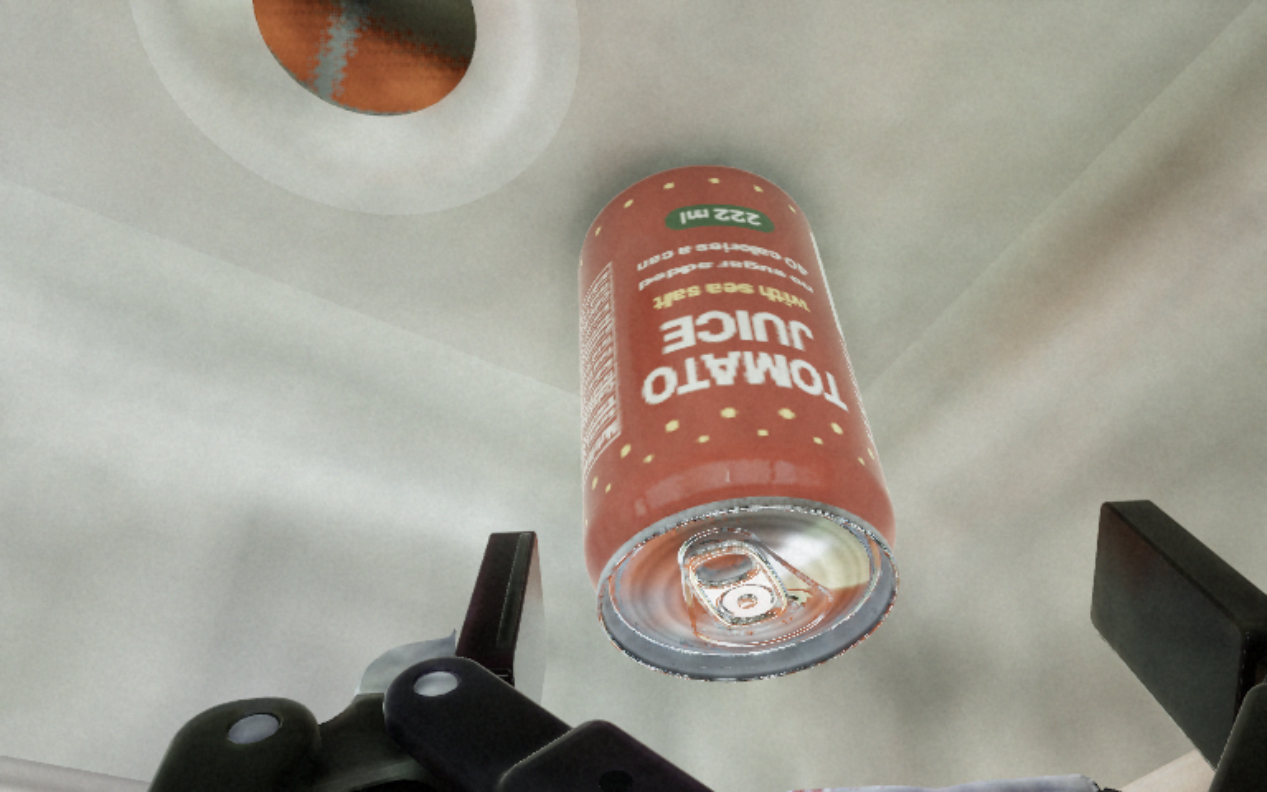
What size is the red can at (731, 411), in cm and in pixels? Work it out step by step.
Real size ≈ 10.9 cm
Edge pixels: (717, 165), (748, 681)
Apparent size = √((748 − 717)² + (681 − 165)²) = 517 px
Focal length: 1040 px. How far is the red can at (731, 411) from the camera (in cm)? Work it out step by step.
Depth = focal length × real size / apparent size = 1040 × 10.9 / 517 = 21.9 cm
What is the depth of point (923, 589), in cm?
30.7
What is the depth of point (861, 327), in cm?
27.5
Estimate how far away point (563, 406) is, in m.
0.29
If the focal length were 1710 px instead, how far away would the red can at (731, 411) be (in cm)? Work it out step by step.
Depth = focal length × real size / apparent size = 1710 × 10.9 / 517 = 36.1 cm
